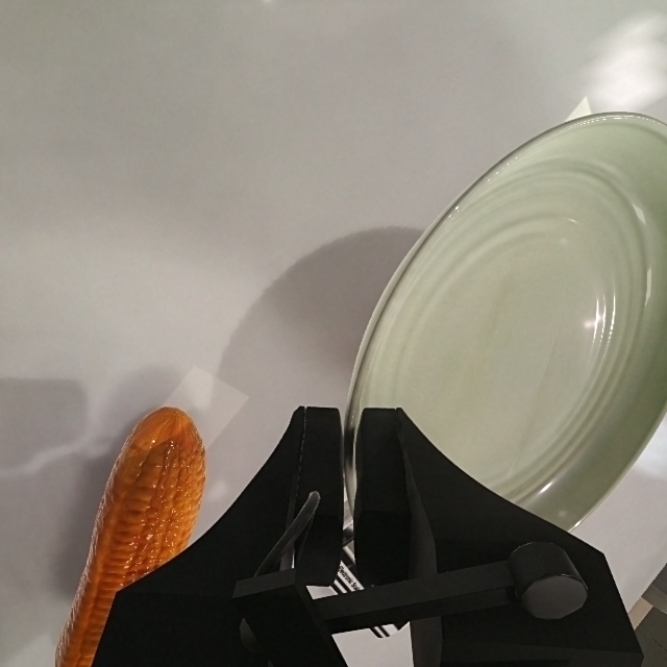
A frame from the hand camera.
- What is the depth value of the point at (381, 504), in centimetres? Digits only.
= 7.6
- What's the distance from my viewpoint to the point at (409, 378), in centimetres? Digits only.
= 14.3
- What's the distance to the point at (77, 644) from the camera position, in centimetres? Digits only.
= 15.1
- Which is farther from the spot the photo was taken from, the point at (666, 303) or the point at (287, 639)?
= point at (666, 303)
- closer one? the point at (665, 322) / the point at (497, 238)
= point at (497, 238)
- What's the as-the-crow-flies distance from the point at (381, 504) to the point at (665, 322), in centimetres? Digits only.
= 19.8
